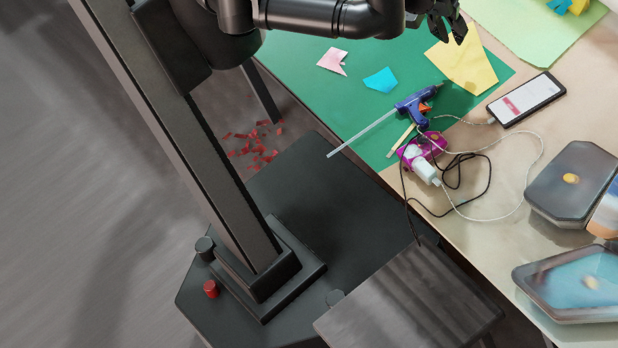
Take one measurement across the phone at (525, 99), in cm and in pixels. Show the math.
Physical span ≈ 16.6 cm
Endpoints: (494, 118), (557, 80)
Span in the image = √((557 - 494)² + (118 - 80)²) = 74 px
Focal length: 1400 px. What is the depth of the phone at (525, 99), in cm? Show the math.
Distance from the camera = focal length · physical span / span in the image = 1400 · 16.6 / 74 = 314.1 cm
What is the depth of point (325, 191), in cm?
372.5
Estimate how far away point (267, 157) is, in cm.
425.1
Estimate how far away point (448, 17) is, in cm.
309.7
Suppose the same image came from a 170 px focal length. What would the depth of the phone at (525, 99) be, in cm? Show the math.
Distance from the camera = focal length · physical span / span in the image = 170 · 16.6 / 74 = 38.1 cm
